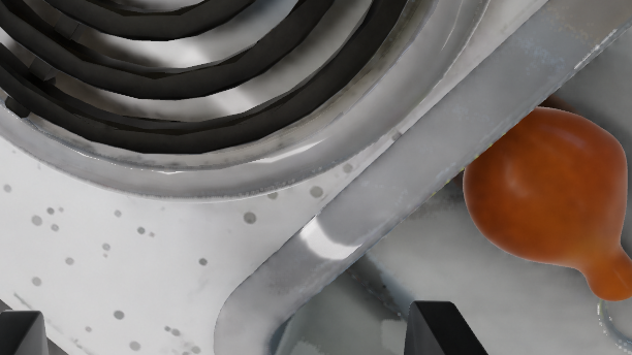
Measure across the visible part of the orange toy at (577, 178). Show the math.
Physical size ~ 4.3 cm
Edges: (536, 261), (602, 128)
Size in the image = sqrt((602 - 536)**2 + (261 - 128)**2) = 148 px
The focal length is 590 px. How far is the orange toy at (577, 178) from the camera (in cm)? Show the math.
Distance = focal length * physical size / size in the image = 590 * 4.3 / 148 = 17.1 cm
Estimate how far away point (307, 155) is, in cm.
12.3
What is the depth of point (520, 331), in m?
0.213
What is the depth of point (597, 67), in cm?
18.0
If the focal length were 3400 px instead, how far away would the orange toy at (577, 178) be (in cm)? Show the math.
Distance = focal length * physical size / size in the image = 3400 * 4.3 / 148 = 98.8 cm
